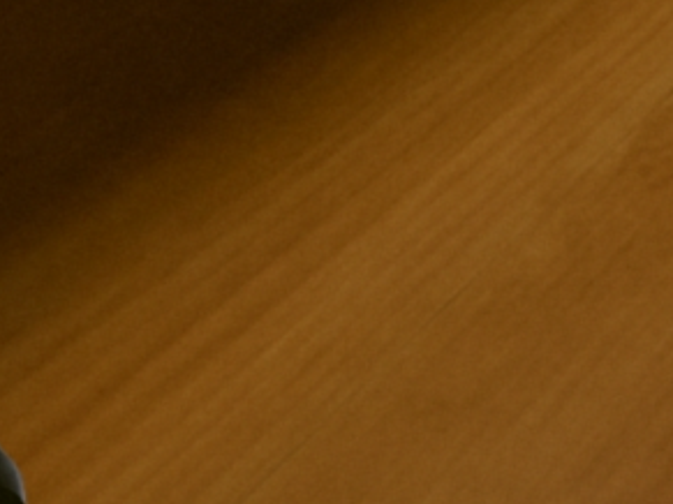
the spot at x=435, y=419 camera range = 0.35 m
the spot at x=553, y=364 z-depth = 0.37 m
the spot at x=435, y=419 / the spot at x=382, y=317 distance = 0.03 m
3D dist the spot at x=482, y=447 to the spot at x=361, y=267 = 0.06 m
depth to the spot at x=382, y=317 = 0.37 m
